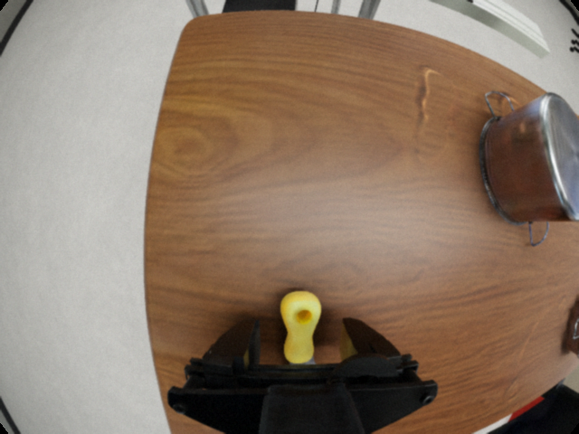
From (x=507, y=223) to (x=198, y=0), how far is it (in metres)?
0.457

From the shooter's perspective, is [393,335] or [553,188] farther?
[393,335]

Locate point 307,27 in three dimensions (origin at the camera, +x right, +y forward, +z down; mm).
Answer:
(14, 148, -145)

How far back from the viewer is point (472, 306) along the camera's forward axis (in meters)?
0.142

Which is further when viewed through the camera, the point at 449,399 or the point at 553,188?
the point at 449,399

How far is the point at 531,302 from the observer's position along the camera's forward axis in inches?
5.59

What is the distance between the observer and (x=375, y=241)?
0.473ft

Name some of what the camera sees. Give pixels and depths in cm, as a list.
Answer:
- toy knife (298, 309): 12.4 cm

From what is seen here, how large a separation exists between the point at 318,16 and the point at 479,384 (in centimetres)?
35.1

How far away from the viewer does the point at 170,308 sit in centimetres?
14.3

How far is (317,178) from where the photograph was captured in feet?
0.476

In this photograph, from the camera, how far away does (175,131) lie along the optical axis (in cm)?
14.6

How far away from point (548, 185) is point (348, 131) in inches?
5.35

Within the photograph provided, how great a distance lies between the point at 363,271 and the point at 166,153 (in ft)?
0.489

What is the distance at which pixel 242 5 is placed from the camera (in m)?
0.311

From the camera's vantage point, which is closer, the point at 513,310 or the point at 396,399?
the point at 396,399

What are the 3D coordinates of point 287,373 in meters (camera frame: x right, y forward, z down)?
(-0.001, 0.085, 0.063)

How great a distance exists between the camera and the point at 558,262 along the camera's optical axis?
0.468 feet
